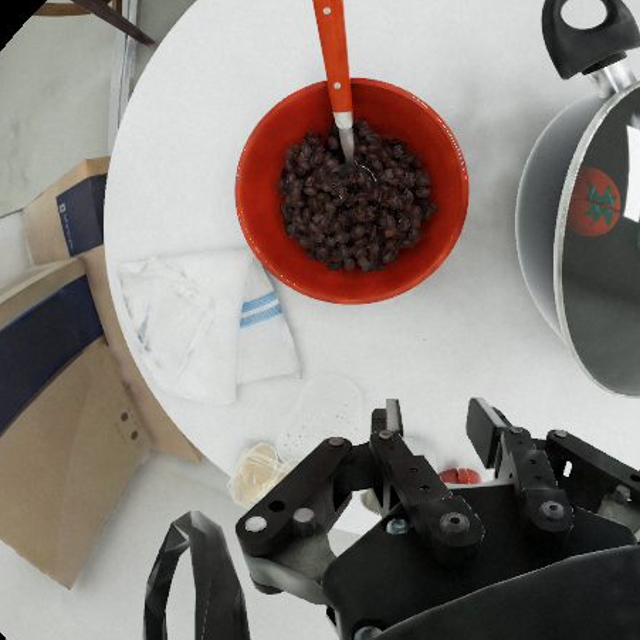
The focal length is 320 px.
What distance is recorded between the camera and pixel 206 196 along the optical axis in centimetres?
28.1

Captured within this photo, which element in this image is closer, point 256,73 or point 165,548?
point 165,548

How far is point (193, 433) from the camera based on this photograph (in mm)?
442

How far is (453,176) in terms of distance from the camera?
0.191m

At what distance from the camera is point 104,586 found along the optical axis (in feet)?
1.530

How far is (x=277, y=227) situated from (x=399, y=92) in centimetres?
13.7

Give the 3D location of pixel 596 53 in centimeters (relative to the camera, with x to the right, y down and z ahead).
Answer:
(13.8, -15.2, 8.5)

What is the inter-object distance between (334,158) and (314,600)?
26.1 centimetres

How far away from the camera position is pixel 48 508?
1.393 feet

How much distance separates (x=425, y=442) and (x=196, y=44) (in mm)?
495

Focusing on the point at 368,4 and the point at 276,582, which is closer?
the point at 276,582

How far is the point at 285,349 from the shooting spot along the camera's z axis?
1.087 ft

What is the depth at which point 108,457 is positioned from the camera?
640mm

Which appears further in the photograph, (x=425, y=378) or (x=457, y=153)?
(x=425, y=378)

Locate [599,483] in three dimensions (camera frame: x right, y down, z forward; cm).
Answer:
(9.2, 5.4, 6.9)

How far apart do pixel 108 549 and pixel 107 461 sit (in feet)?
0.786

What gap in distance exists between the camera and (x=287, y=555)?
0.217 ft
